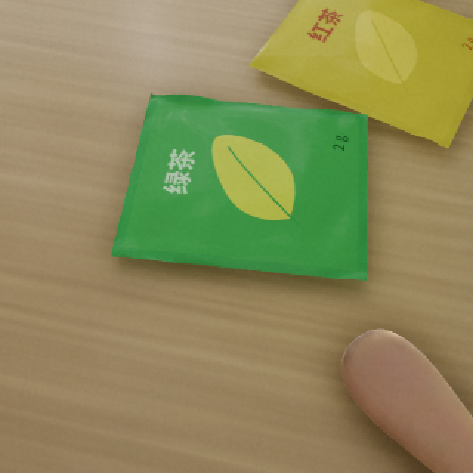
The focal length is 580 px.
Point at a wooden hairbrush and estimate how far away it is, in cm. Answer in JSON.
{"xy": [388, 361], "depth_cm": 15.0}
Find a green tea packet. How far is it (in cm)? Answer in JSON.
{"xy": [311, 222], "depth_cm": 17.9}
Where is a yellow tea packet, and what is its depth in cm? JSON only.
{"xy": [368, 62], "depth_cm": 21.1}
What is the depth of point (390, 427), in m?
0.145
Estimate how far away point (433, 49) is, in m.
0.215
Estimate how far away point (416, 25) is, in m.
0.221
